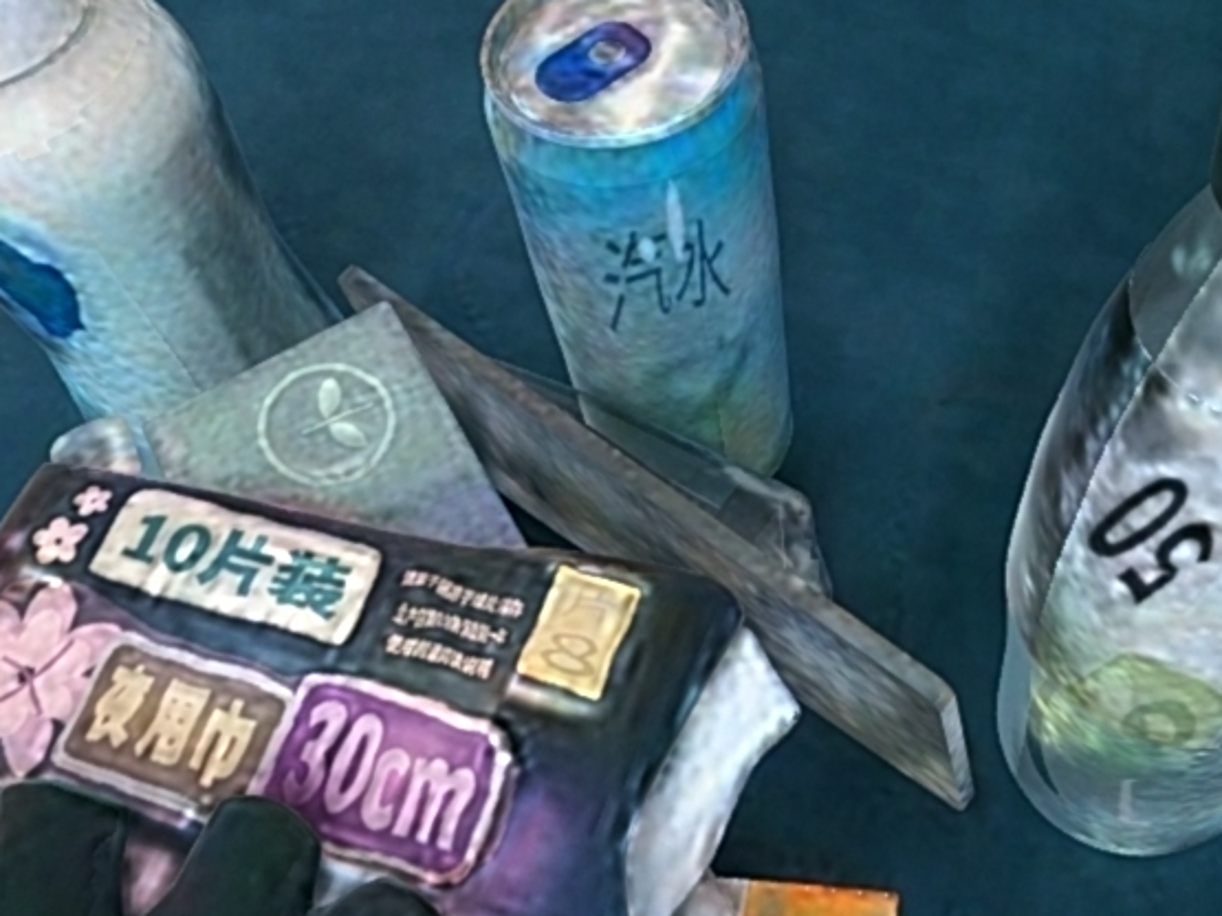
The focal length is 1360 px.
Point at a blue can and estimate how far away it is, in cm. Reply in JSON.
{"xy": [652, 155], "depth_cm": 26.7}
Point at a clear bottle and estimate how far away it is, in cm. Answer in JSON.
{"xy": [1143, 586], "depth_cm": 22.3}
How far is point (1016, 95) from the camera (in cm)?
46.6
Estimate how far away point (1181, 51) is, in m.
0.47
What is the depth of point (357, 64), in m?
0.49
